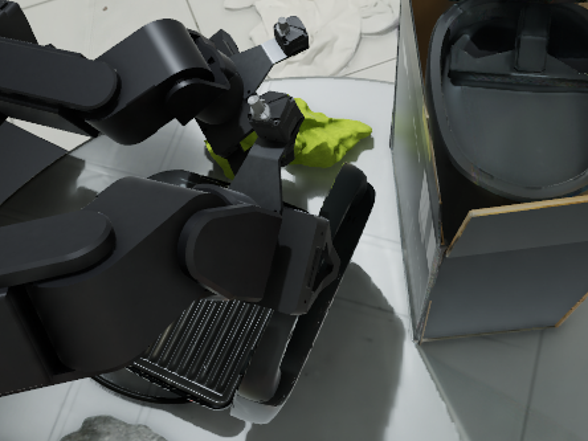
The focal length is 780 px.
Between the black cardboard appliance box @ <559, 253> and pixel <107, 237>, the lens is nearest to pixel <107, 237>.
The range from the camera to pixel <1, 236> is 15.7 inches.
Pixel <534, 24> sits 22.8 inches from the camera.
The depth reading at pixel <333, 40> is 68.2 inches.
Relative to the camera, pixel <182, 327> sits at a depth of 30.2 inches.
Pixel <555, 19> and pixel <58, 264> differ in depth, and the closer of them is pixel <58, 264>.
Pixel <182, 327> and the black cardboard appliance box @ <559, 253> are 14.9 inches apart.
